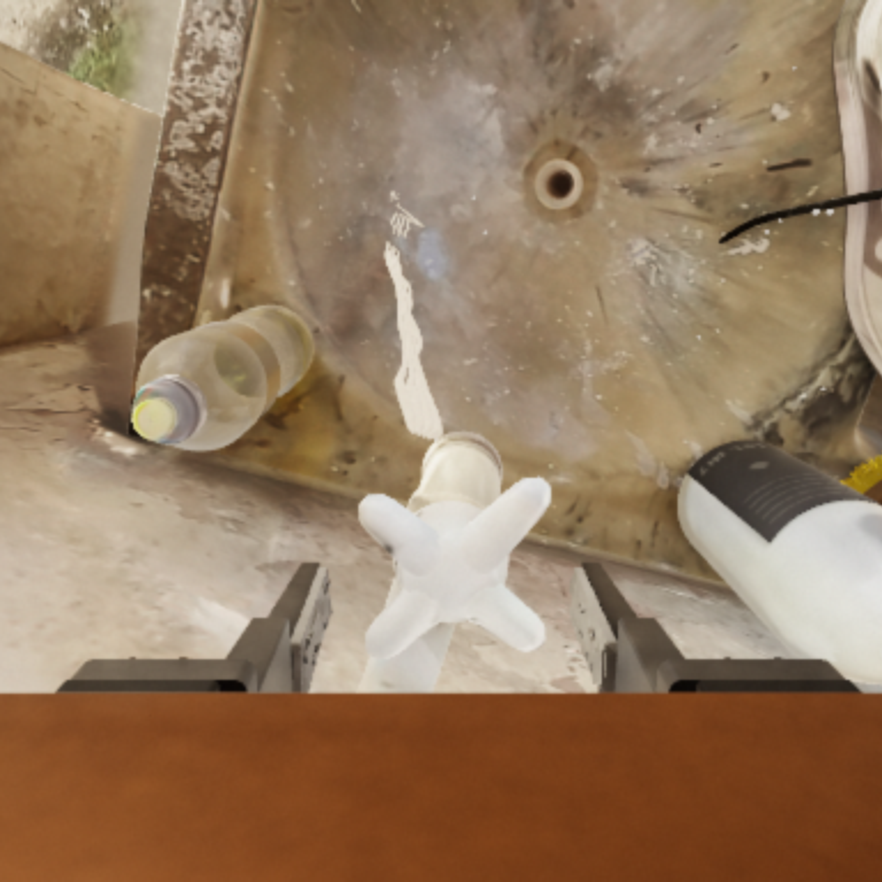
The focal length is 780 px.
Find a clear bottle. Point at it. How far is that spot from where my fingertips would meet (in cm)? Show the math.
Where the fingertips would meet: pixel (450, 594), depth: about 19.1 cm
Clear bottle: pixel (251, 377), depth: about 35.6 cm
Ahead = object depth - fingertip depth = 35.6 - 19.1 = 16.5 cm
Right of the fingertips: about -8.8 cm
Down from the fingertips: about -6.6 cm
Total distance = sqrt(ahead^2 + right^2 + down^2) = sqrt(16.5^2 + (-8.8)^2 + (-6.6)^2) = 19.8 cm
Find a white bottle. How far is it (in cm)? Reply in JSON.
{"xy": [844, 614], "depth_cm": 37.5}
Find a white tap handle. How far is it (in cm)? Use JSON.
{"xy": [446, 540], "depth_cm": 19.2}
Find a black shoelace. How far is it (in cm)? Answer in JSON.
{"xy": [850, 198], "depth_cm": 50.0}
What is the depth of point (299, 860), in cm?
7.8
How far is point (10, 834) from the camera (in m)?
0.082
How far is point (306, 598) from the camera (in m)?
0.170
